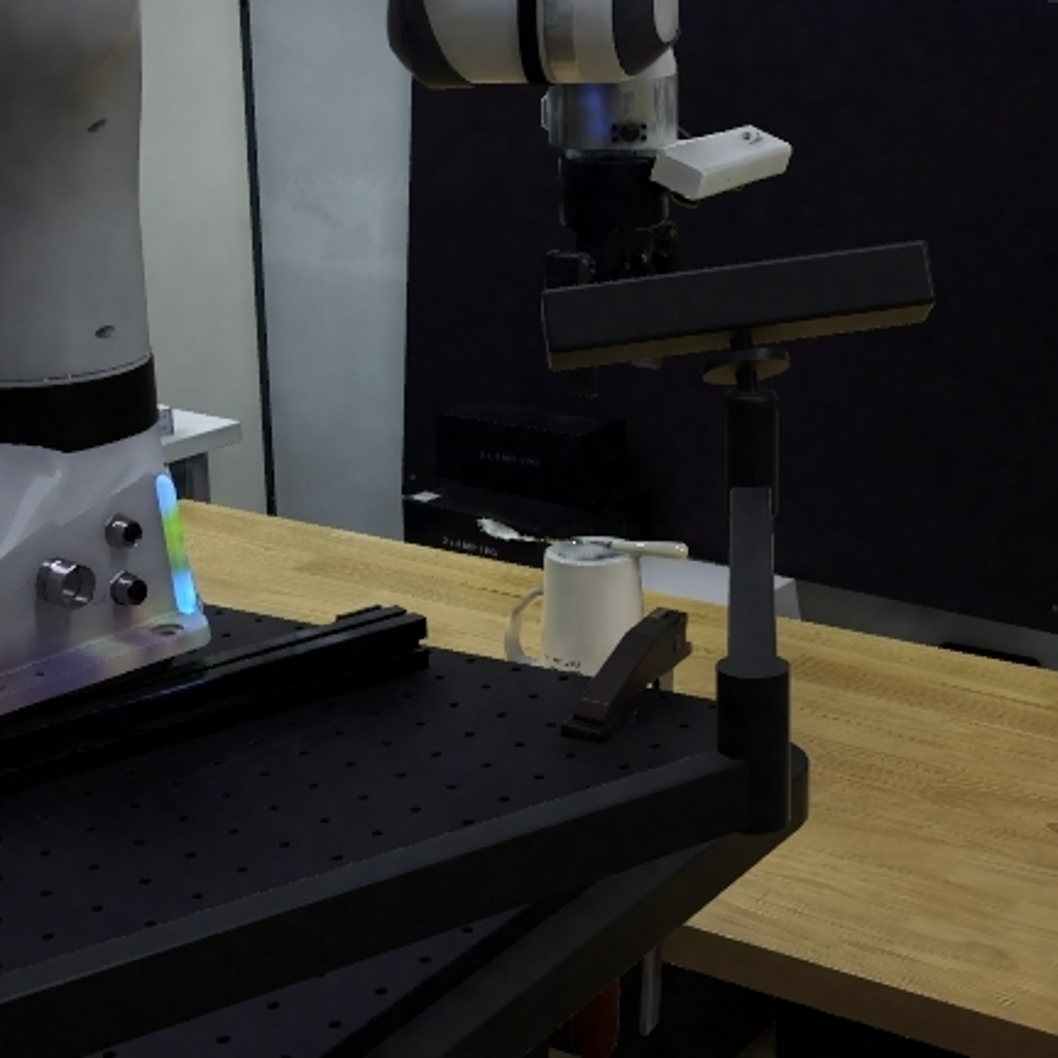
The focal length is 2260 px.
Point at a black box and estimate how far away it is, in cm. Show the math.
Position in the image: (557, 442)
Endpoints: (436, 436), (626, 463)
Size in the image = √((626 − 436)² + (463 − 436)²) = 192 px
Actual size ≈ 22.0 cm
Distance = focal length × actual size ÷ size in the image = 2260 × 22.0 ÷ 192 = 259.0 cm
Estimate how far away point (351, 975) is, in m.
0.90
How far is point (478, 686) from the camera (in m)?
1.20
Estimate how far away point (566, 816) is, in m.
0.75
